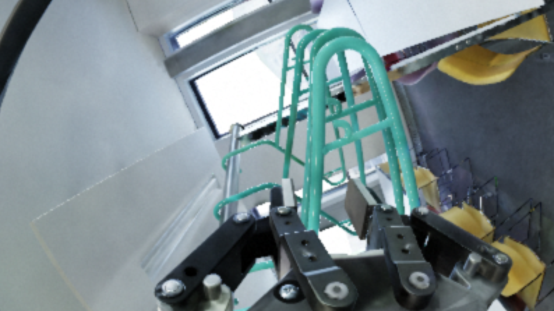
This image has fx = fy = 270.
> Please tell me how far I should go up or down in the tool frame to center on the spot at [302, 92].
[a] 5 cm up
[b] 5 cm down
a
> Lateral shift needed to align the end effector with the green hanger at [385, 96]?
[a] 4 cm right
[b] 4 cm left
a
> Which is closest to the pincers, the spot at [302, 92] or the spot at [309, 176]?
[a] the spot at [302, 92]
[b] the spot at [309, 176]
b
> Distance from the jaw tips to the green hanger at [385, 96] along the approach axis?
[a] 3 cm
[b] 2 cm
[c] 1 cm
c
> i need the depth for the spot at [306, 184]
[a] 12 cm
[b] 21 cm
b
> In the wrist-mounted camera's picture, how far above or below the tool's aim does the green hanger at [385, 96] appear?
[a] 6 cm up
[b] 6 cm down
a
